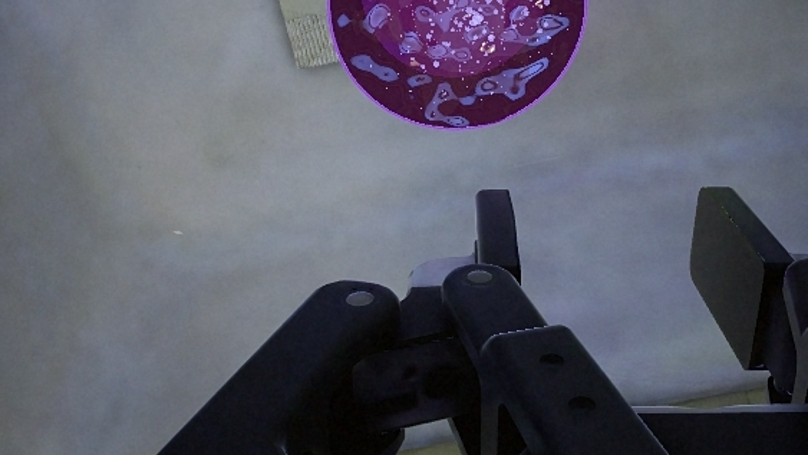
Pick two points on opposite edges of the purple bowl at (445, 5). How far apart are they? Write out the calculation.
Real span ≈ 12.2 cm
Edges: (327, 2), (588, 2)
Span in pixels = 588 - 327 = 261 px
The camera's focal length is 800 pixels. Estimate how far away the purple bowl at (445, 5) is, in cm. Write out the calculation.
Distance from the camera = focal length · real span / span in pixels = 800 · 12.2 / 261 = 37.4 cm
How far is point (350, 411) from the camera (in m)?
0.121
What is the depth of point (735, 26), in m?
0.435
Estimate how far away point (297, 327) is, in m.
0.112
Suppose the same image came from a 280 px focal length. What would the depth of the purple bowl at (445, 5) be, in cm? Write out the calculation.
Distance from the camera = focal length · real span / span in pixels = 280 · 12.2 / 261 = 13.1 cm
